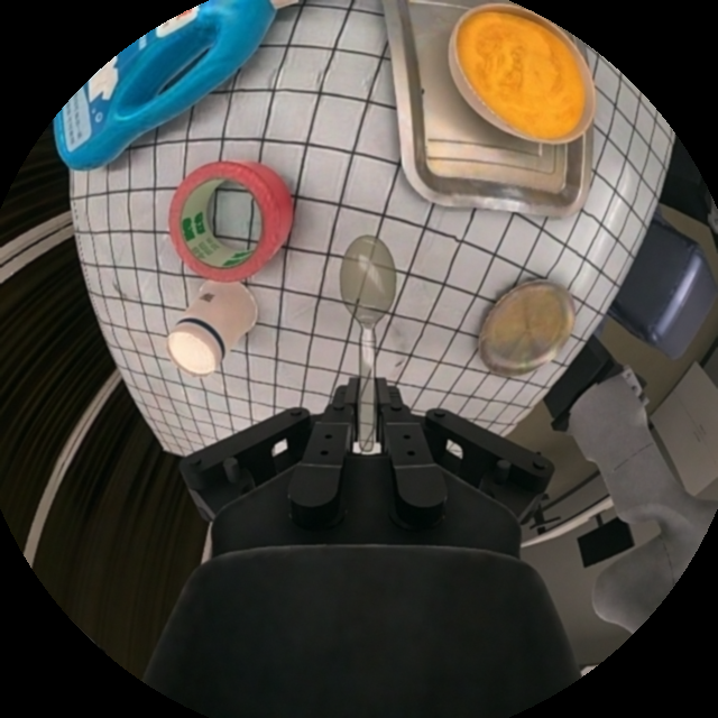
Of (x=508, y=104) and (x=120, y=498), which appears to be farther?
(x=120, y=498)

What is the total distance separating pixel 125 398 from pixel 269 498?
917 mm

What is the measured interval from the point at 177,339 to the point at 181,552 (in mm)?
713

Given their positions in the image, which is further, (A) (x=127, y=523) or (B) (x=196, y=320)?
(A) (x=127, y=523)

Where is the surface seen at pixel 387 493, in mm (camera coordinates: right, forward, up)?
(8, 67, -37)

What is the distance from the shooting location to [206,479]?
0.233 feet

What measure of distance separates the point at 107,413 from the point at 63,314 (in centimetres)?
37.5

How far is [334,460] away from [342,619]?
56mm

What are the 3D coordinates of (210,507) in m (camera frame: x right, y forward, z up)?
(-0.045, 0.064, -0.045)

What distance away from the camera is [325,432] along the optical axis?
0.286 ft

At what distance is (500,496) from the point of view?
0.07 meters

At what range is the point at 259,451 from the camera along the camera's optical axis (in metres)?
0.09

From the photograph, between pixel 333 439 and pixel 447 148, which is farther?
pixel 447 148

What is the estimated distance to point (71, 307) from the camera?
1.097 feet

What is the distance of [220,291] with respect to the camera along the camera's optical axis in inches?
8.82

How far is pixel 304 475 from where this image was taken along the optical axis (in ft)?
0.21

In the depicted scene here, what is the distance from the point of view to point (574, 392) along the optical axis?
0.36 metres
